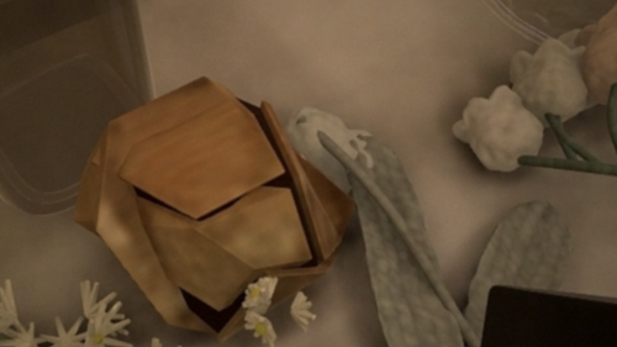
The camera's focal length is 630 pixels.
- fingers to the grey green leaf stem at (404, 300) forward along the gripper's axis: 59 millimetres
- Wrist image vertical direction from the gripper's centerline for the bell flower stem at (573, 77): up
- measured depth of the white flower sprig at (9, 310): 163 millimetres
